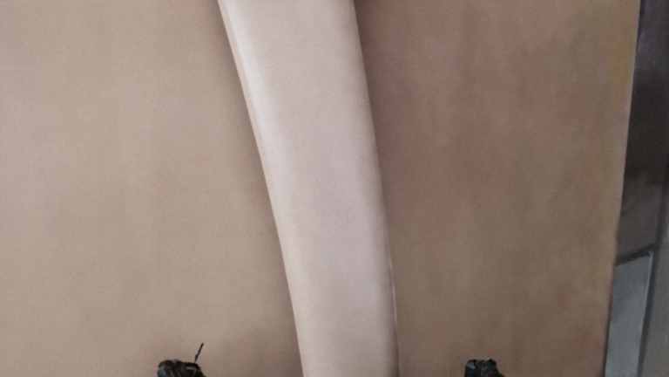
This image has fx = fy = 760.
In the photo, the point at x=209, y=346 is found to the left of the gripper.
The point at x=593, y=90 is located 6.9 cm from the end effector's fingertips.
The horizontal and vertical correction to target the point at x=429, y=171 is 1.5 cm to the right and 1.8 cm up.
The z-distance from the camera to the point at x=209, y=346 is 10.7 cm.
Relative to the camera, the point at x=429, y=171 sits at a depth of 11.6 cm.
